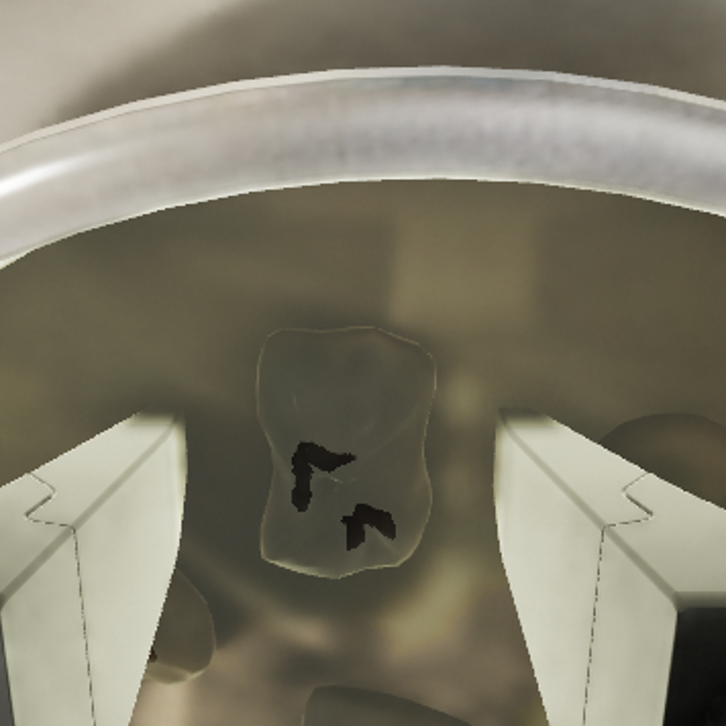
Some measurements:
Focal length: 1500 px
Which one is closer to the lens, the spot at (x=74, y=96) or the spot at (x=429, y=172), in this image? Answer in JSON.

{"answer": "spot at (x=429, y=172)"}

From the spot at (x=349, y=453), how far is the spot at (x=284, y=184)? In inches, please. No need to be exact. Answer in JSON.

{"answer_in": 2}

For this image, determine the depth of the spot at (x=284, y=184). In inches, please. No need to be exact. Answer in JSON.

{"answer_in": 6}

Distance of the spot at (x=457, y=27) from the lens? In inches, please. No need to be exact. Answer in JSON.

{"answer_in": 8}

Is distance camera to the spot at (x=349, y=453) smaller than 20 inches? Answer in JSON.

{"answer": true}

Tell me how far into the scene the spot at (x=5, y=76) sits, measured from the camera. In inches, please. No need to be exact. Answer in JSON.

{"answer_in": 8}

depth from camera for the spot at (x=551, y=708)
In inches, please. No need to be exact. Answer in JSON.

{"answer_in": 7}

